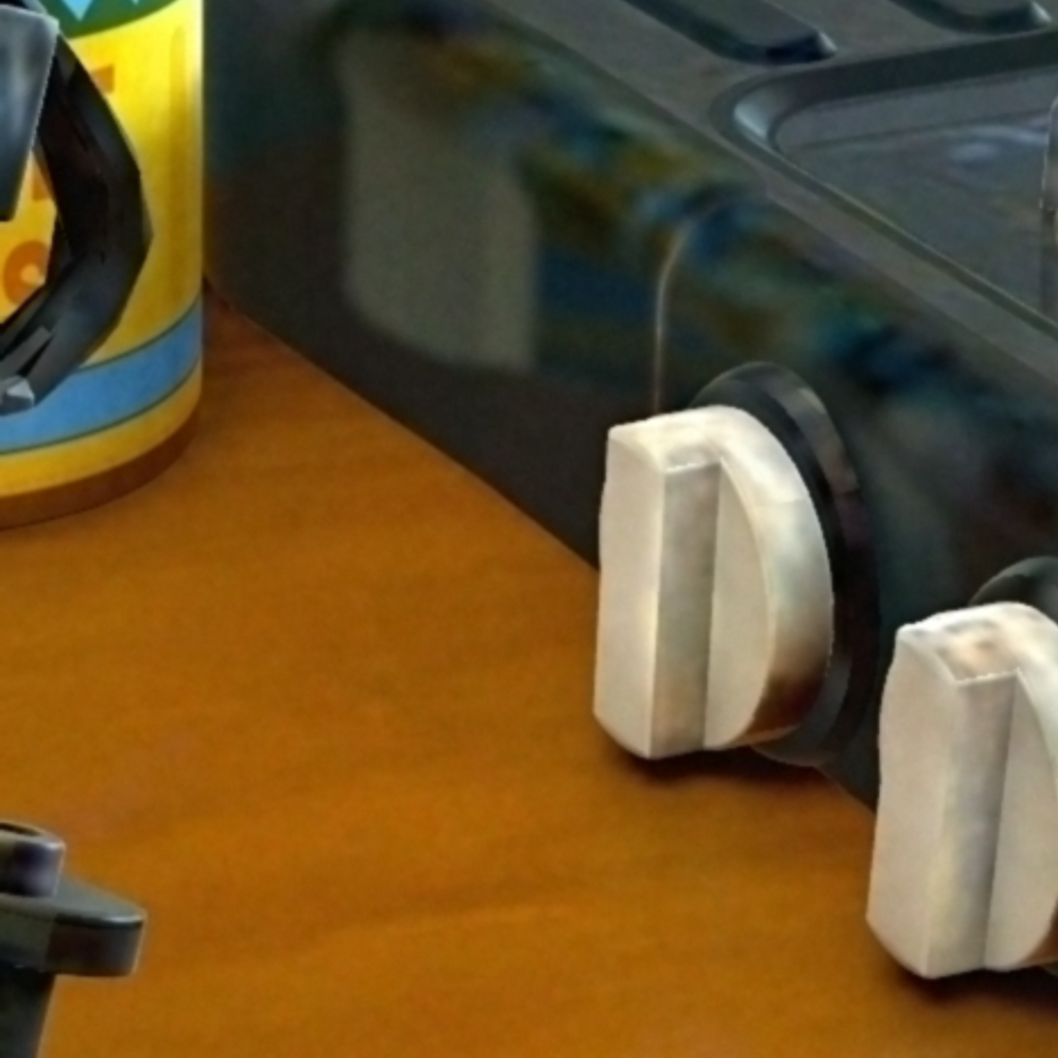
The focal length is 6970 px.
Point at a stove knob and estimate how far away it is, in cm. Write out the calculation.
Pixel: (1043, 814)
Opposite edges: (992, 969), (1017, 603)
Span in the image = √((1017 − 992)² + (969 − 603)²) = 367 px
True span ≈ 3.0 cm
Distance from the camera = focal length × true span / span in the image = 6970 × 3.0 / 367 = 57.0 cm
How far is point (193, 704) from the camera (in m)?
0.62
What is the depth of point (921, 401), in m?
0.59
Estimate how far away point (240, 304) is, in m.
0.71
